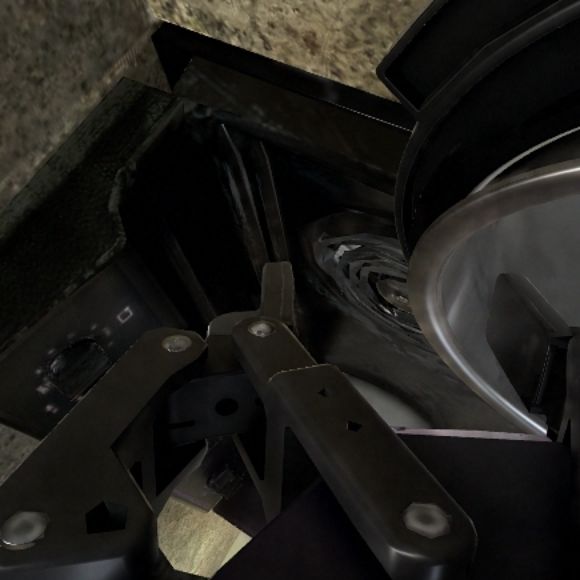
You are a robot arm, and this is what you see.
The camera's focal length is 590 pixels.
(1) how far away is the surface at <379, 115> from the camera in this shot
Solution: 44.0 centimetres
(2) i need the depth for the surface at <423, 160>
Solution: 16.9 centimetres
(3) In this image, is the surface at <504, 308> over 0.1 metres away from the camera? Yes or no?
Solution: yes
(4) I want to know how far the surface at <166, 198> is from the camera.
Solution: 51.2 centimetres
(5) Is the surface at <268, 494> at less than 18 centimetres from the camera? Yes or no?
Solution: yes
